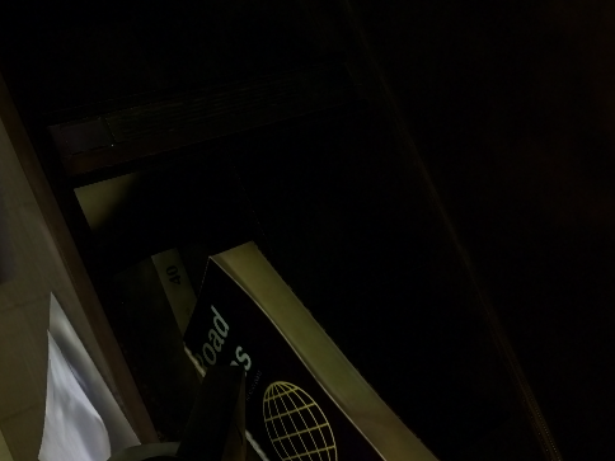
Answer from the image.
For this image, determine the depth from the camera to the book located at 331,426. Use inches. 16.8 in
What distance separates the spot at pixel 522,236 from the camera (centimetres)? 50.0 cm
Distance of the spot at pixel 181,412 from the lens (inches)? 23.0 in
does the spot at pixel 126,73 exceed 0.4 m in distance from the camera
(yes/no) yes
